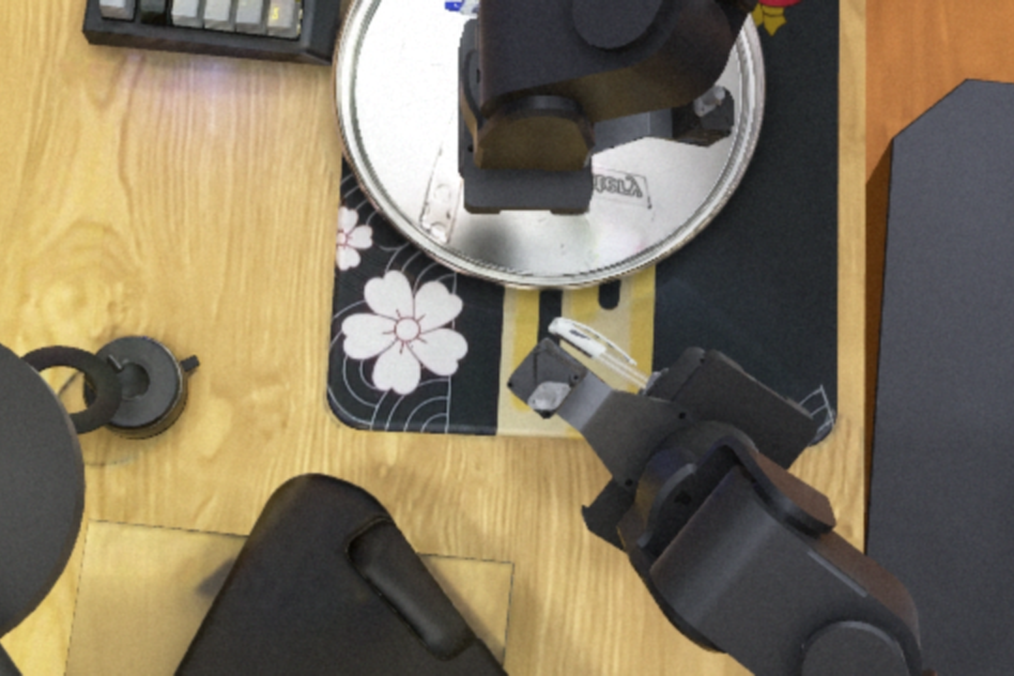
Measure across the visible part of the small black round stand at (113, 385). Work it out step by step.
Real size ≈ 5.5 cm
Endpoints: (108, 341), (120, 437)
Apparent size = √((120 − 108)² + (437 − 341)²) = 97 px
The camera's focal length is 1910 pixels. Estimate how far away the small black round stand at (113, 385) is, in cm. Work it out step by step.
Distance = focal length × real size ÷ apparent size = 1910 × 5.5 ÷ 97 = 108.3 cm
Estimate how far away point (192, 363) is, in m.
1.114
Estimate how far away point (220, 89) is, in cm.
115.6
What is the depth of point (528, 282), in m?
1.118
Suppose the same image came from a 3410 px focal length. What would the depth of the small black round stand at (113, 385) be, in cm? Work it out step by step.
Distance = focal length × real size ÷ apparent size = 3410 × 5.5 ÷ 97 = 193.4 cm
